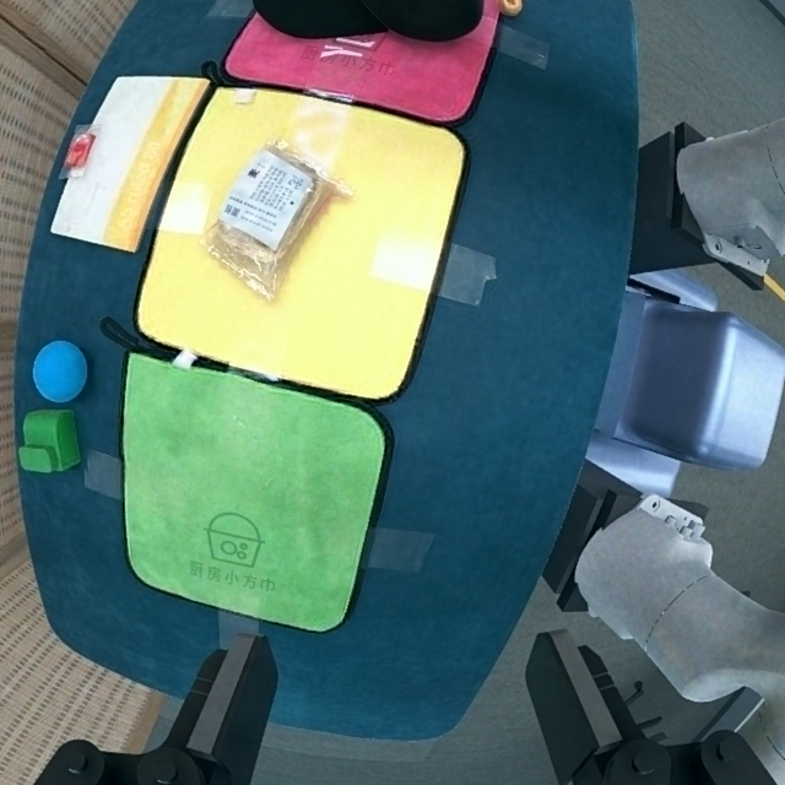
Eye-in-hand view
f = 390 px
Query: Estimate how much forward motion is left before the fingertips draw even with the blue ball. [mm]
Result: About 219 mm
Query: What's the left-right and up-down distance between where the gripper is pointing and the spot at pixel (410, 96) in mm?
Result: Right: 16 mm, up: 313 mm
Query: Please say if the pink cloth at (449, 97) is on the left or right of the tool.
Result: Right
Query: Along the gripper's pointing direction, how far is the fingertip plane from the wrapped bread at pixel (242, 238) in mm?
Result: About 250 mm
Query: State the gripper-frame displacement from the fingertips to the spot at pixel (393, 276). [mm]
Result: Left: 2 mm, up: 115 mm, forward: 295 mm
